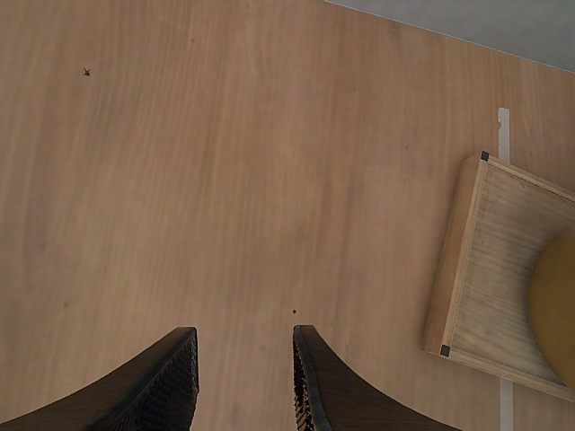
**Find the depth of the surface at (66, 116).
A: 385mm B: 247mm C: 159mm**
B

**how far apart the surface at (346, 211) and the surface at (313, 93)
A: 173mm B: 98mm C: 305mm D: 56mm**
B

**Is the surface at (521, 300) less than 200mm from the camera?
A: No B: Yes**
A

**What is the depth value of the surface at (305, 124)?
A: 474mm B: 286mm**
B

